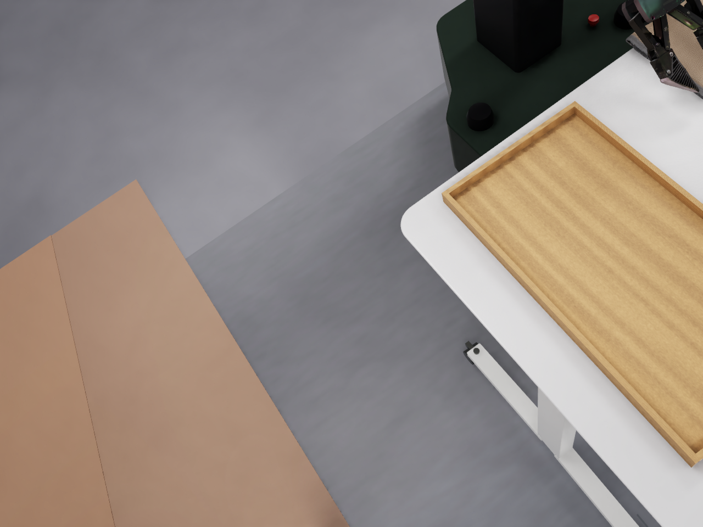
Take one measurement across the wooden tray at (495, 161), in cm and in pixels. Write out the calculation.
Physical size ≈ 24.3 cm
Edge pixels: (449, 193), (574, 107)
Size in the image = √((574 - 449)² + (193 - 107)²) = 152 px
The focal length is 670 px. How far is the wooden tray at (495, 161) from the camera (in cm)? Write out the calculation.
Depth = focal length · physical size / size in the image = 670 · 24.3 / 152 = 107.1 cm
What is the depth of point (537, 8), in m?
1.583
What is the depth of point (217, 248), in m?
2.081
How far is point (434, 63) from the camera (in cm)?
223.2
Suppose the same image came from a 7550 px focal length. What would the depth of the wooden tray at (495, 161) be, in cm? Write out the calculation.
Depth = focal length · physical size / size in the image = 7550 · 24.3 / 152 = 1207.0 cm
